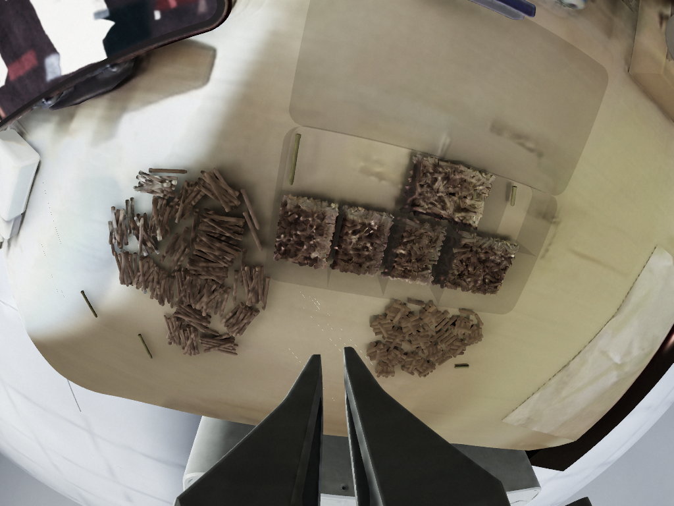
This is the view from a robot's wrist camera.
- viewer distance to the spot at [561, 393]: 21 cm
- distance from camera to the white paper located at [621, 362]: 20 cm
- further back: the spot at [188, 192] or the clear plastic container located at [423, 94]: The spot at [188, 192]
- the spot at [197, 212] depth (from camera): 14 cm
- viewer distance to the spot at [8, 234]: 12 cm
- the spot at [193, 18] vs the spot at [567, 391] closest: The spot at [193, 18]
